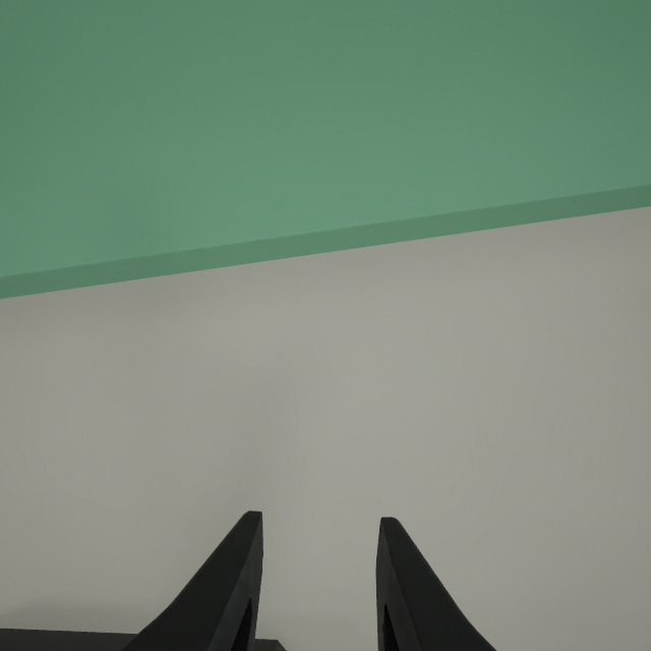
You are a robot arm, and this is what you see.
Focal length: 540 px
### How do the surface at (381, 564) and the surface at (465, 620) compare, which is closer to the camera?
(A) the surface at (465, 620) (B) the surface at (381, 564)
A

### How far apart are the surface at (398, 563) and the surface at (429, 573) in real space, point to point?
5 mm

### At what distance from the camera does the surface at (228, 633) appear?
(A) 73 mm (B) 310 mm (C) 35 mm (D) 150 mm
A

